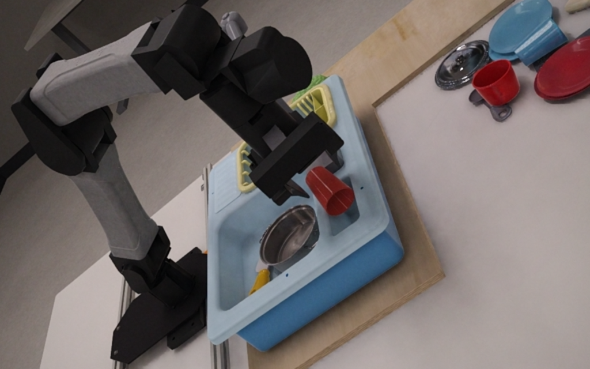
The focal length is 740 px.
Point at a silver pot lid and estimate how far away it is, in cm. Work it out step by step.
Position in the image: (465, 56)
Edge pixels: (439, 87), (486, 40)
Apparent span = √((486 − 439)² + (87 − 40)²) = 66 px
Real span ≈ 9.6 cm
Depth = focal length × real span / apparent span = 740 × 9.6 / 66 = 107.6 cm
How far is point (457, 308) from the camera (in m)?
0.805
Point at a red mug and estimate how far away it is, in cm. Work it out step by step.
Position in the image: (504, 89)
Edge pixels: (478, 92), (515, 74)
Apparent span = √((515 − 478)² + (92 − 74)²) = 41 px
Real span ≈ 5.2 cm
Depth = focal length × real span / apparent span = 740 × 5.2 / 41 = 93.9 cm
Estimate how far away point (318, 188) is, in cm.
91.0
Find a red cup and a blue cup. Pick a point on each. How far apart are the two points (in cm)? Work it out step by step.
Red cup: pixel (324, 191), depth ≈ 90.1 cm
Blue cup: pixel (547, 32), depth ≈ 95.9 cm
Offset across the image ≈ 35.7 cm
Depth offset = 95.9 − 90.1 = 5.8 cm
Straight-line distance = √(offset across the image² + depth offset²) = √(35.7² + 5.8²) = 36.2 cm
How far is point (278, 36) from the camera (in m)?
0.736
